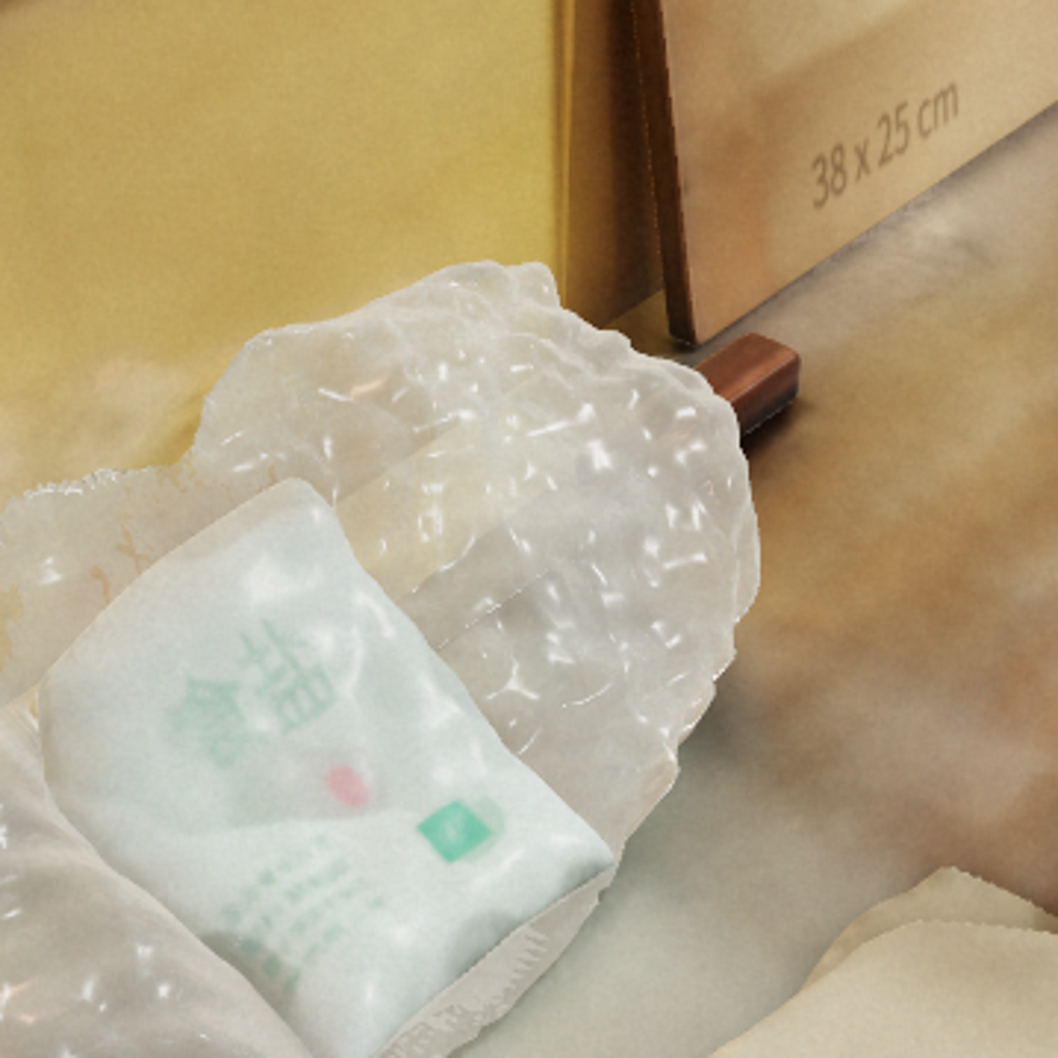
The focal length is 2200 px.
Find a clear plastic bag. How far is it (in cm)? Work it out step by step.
Pixel: (617, 496)
Opposite edges: (174, 465), (530, 984)
Size in the image = sqrt((530 - 174)^2 + (984 - 465)^2) = 629 px
Physical size ≈ 21.0 cm
Depth = focal length * physical size / size in the image = 2200 * 21.0 / 629 = 73.4 cm
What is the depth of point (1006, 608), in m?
0.803
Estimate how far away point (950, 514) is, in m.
0.847
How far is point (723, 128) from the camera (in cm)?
90.3
